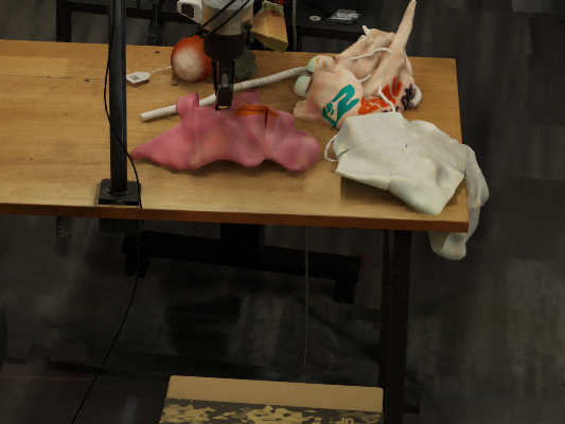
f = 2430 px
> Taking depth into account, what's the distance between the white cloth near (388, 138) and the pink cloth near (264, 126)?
22 centimeters.
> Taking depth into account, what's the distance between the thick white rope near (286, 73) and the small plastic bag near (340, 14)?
25 centimeters.
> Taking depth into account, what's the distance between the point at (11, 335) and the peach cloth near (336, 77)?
124 centimeters.
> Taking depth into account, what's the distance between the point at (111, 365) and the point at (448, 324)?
76 centimeters.
